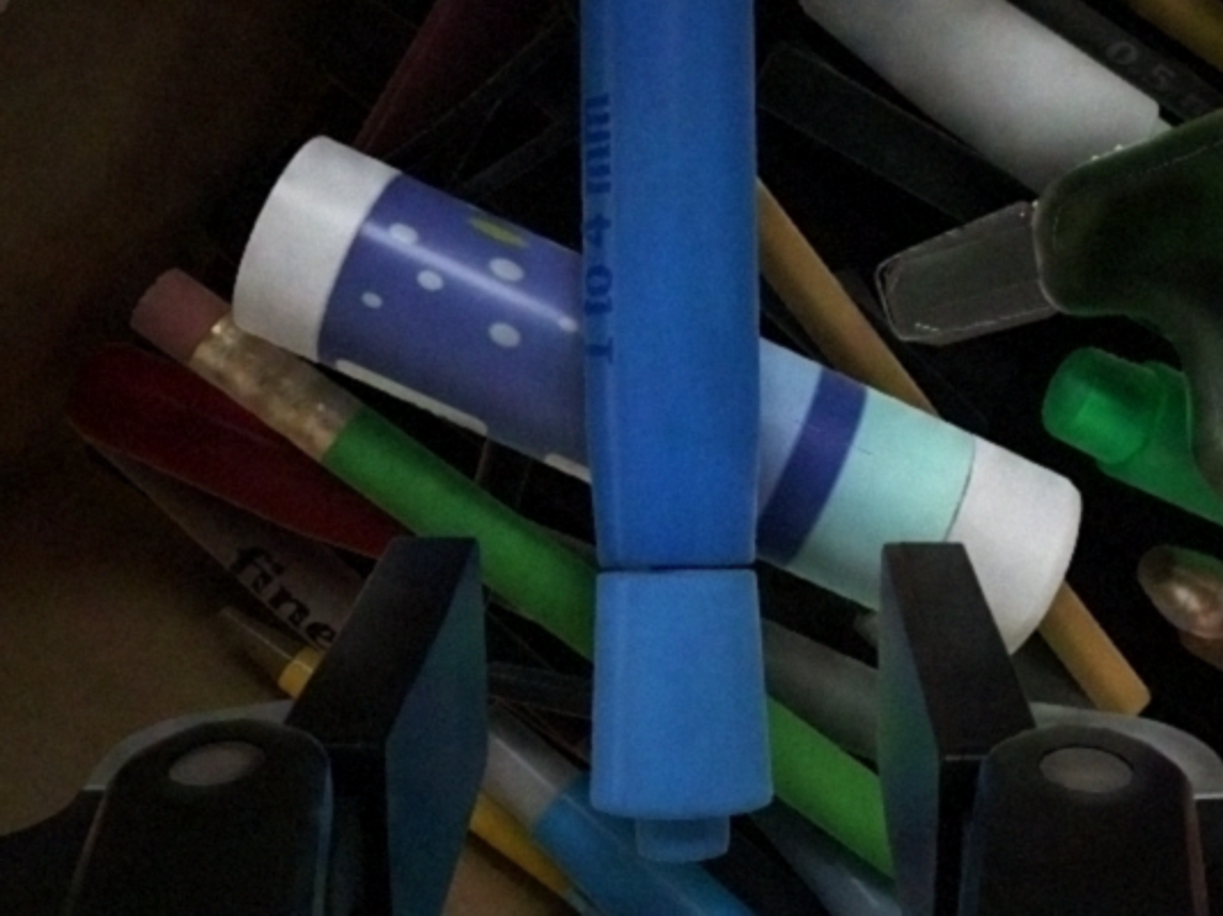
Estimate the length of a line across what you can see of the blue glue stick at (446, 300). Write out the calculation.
Real size ≈ 2.2 cm
Endpoints: (403, 398), (486, 211)
Size in the image = √((486 − 403)² + (398 − 211)²) = 205 px
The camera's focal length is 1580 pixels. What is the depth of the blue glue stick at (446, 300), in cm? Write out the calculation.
Depth = focal length × real size / size in the image = 1580 × 2.2 / 205 = 17.0 cm
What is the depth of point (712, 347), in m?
0.151
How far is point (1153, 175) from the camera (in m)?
0.175
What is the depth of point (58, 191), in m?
0.175
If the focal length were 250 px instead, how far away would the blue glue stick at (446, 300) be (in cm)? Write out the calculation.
Depth = focal length × real size / size in the image = 250 × 2.2 / 205 = 2.7 cm
